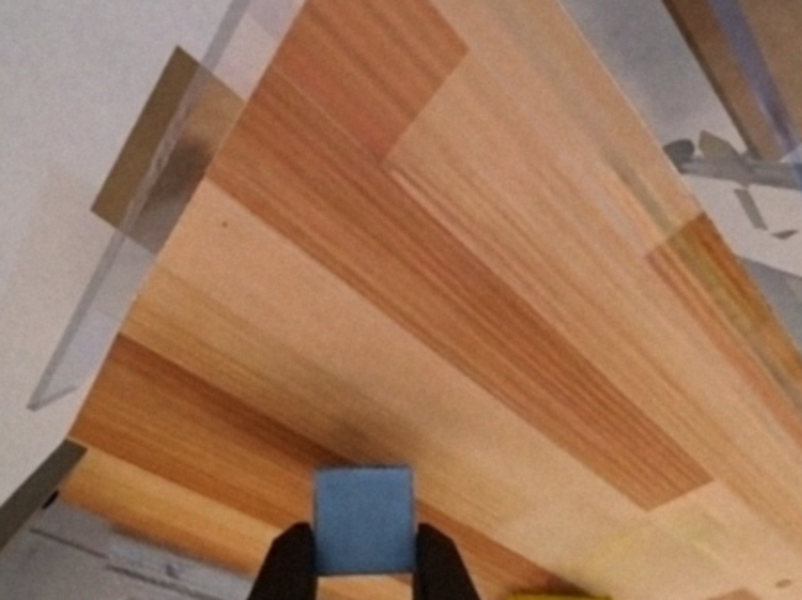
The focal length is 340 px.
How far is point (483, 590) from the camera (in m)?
0.19
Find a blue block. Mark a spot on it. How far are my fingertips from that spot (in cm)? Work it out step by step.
Where the fingertips would meet: pixel (364, 543), depth ≈ 10.3 cm
Blue block: pixel (375, 500), depth ≈ 9.8 cm
Ahead = object depth - fingertip depth = 9.8 - 10.3 = -0.5 cm
Right of the fingertips ≈ 0.3 cm
Down from the fingertips ≈ -1.6 cm
Total distance = √(ahead² + right² + down²) = √((-0.5)² + 0.3² + (-1.6)²) = 1.7 cm
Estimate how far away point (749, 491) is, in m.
0.14
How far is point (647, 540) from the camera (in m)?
0.16
